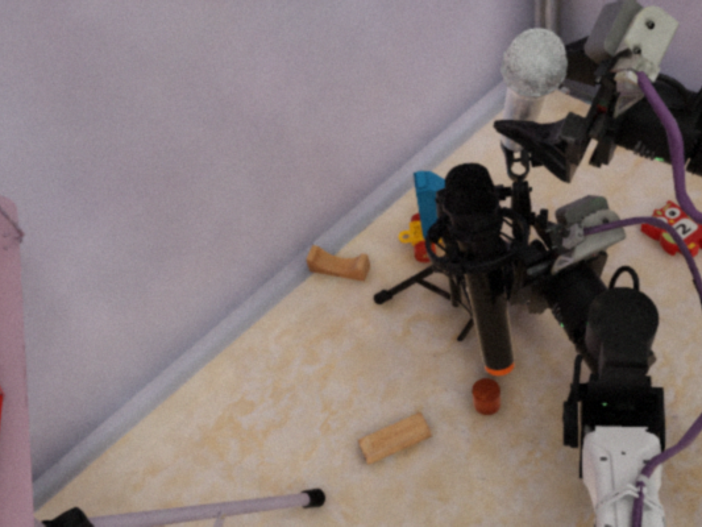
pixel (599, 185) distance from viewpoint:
1.088 meters
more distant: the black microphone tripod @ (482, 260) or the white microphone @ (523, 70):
the black microphone tripod
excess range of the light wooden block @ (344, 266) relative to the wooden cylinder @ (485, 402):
0.174 meters
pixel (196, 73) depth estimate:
0.834 meters
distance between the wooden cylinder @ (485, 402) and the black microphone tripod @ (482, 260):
0.189 meters
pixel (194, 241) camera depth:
0.951 meters
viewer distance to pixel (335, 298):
1.048 meters
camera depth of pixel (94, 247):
0.850 meters
